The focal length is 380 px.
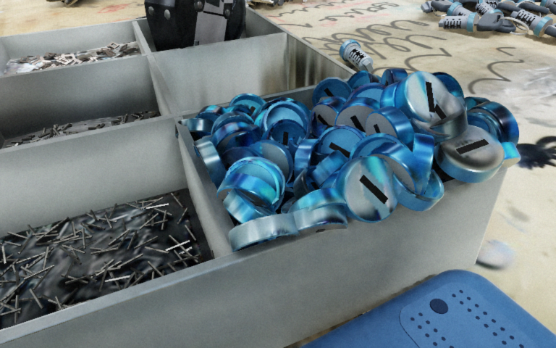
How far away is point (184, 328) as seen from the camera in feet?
0.303

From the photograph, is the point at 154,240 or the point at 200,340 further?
the point at 154,240

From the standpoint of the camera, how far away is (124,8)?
1.625 feet

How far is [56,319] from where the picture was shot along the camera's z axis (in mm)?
77

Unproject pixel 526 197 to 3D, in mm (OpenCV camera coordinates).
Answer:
(111, 11, 169)

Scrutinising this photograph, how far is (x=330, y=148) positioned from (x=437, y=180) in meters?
0.035

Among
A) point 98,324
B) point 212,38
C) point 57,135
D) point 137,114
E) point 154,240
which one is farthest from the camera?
point 212,38

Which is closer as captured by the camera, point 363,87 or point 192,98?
point 363,87

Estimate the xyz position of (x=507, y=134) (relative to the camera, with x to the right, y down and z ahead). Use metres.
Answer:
(0.067, -0.011, 0.110)

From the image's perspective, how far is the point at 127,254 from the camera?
133 millimetres

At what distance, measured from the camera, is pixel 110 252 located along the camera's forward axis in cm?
13.4

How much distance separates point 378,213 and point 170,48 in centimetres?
17.7

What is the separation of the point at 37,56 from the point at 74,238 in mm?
170

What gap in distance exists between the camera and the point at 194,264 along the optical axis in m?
0.130

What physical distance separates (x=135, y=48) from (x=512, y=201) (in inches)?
9.45

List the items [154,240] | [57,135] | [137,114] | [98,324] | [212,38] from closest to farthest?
[98,324] < [154,240] < [57,135] < [137,114] < [212,38]

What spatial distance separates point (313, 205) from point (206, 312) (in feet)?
0.122

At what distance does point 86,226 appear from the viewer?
0.145 meters

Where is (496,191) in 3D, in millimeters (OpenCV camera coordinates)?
(68, 5, 118)

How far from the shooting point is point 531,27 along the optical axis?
34.5cm

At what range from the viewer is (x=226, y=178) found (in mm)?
105

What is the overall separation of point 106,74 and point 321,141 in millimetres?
144
